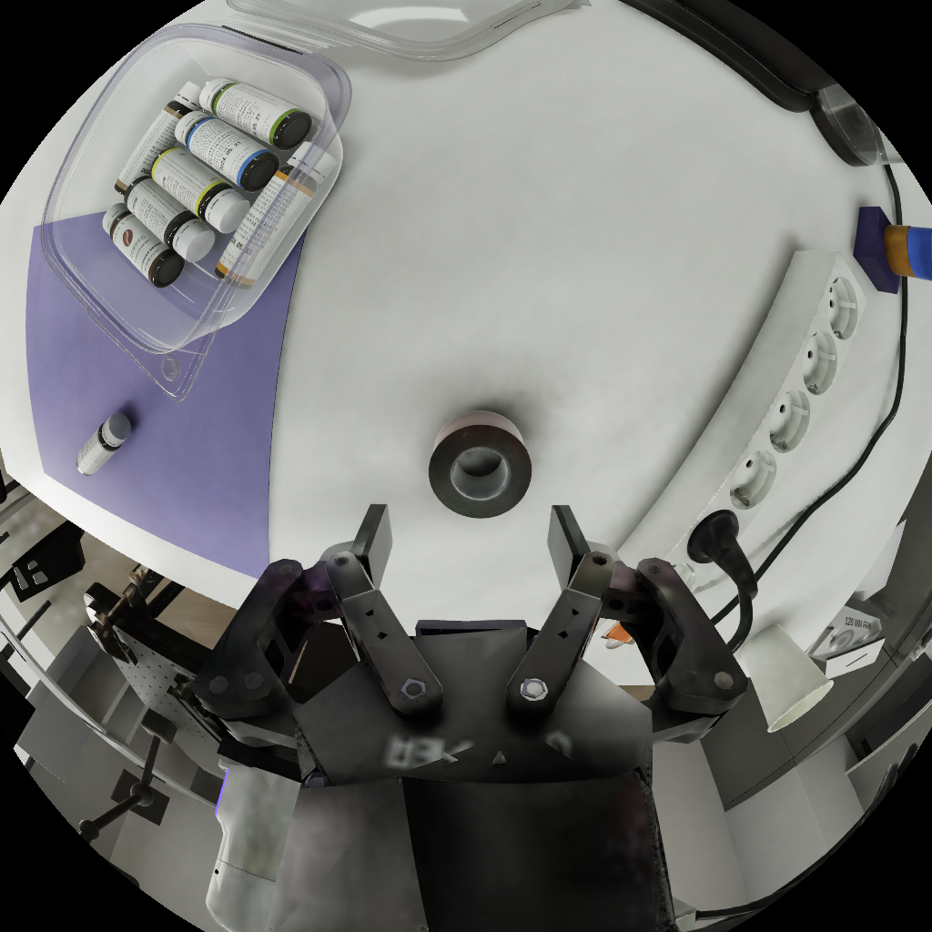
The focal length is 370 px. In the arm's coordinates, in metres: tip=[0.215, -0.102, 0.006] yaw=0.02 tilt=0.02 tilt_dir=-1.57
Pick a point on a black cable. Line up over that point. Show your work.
Black cable: at (878, 433)
Spot straight below the gripper: (469, 469)
Error right in the image ≈ 0.385 m
Error up in the image ≈ 0.038 m
Image right, in the arm's axes = (cos(yaw), sin(yaw)) = (cos(0.02), sin(0.02)) = (1.000, 0.020)
Image up, in the arm's axes = (-sin(yaw), cos(yaw)) = (-0.020, 1.000)
Move = error right × image right + error up × image up = 0.385 × (1.000, 0.020) + 0.038 × (-0.020, 1.000) = (0.384, 0.046) m
New position = tip + move = (0.215, -0.102) + (0.384, 0.046) = (0.599, -0.056) m
Length of the move = √(0.384² + 0.046²) = 0.387 m
Lined up to begin with (within 0.02 m)? 0.387 ≥ 0.02, so no
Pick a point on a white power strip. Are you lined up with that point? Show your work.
White power strip: at (769, 382)
Spot straight below the gripper: (469, 469)
Error right in the image ≈ 0.167 m
Error up in the image ≈ 0.068 m
Image right, in the arm's axes = (cos(yaw), sin(yaw)) = (cos(0.02), sin(0.02)) = (1.000, 0.020)
Image up, in the arm's axes = (-sin(yaw), cos(yaw)) = (-0.020, 1.000)
Move = error right × image right + error up × image up = 0.167 × (1.000, 0.020) + 0.068 × (-0.020, 1.000) = (0.166, 0.071) m
New position = tip + move = (0.215, -0.102) + (0.166, 0.071) = (0.381, -0.031) m
Length of the move = √(0.166² + 0.071²) = 0.181 m
Lined up (within 0.02 m)? 0.181 ≥ 0.02, so no
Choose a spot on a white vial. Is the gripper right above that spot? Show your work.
White vial: at (211, 194)
Spot straight below the gripper: (469, 469)
Error right in the image ≈ -0.127 m
Error up in the image ≈ 0.164 m
Image right, in the arm's axes = (cos(yaw), sin(yaw)) = (cos(0.02), sin(0.02)) = (1.000, 0.020)
Image up, in the arm's axes = (-sin(yaw), cos(yaw)) = (-0.020, 1.000)
Move = error right × image right + error up × image up = -0.127 × (1.000, 0.020) + 0.164 × (-0.020, 1.000) = (-0.130, 0.161) m
New position = tip + move = (0.215, -0.102) + (-0.130, 0.161) = (0.085, 0.059) m
Length of the move = √((-0.130)² + 0.161²) = 0.207 m
Lined up (within 0.02 m)? 0.207 ≥ 0.02, so no
